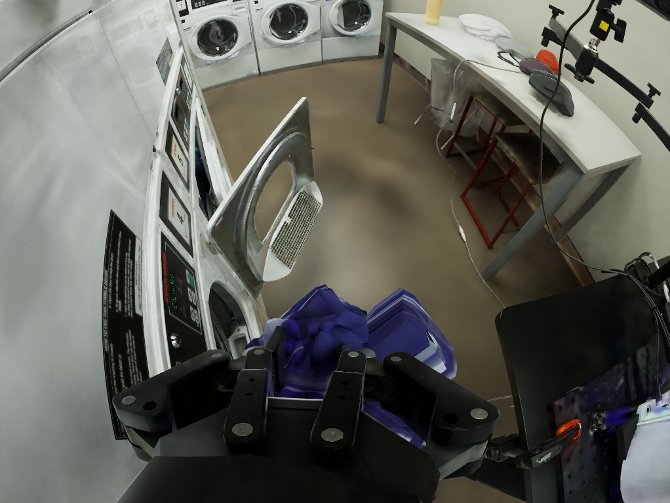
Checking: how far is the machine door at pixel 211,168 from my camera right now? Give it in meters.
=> Somewhere near 0.709 m.
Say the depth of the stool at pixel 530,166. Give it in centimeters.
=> 115.4 cm.
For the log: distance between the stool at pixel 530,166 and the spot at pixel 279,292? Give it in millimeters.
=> 1432 mm or so.
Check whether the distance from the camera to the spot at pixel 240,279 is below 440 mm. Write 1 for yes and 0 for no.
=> 0
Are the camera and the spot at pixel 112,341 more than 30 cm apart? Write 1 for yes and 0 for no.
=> 0
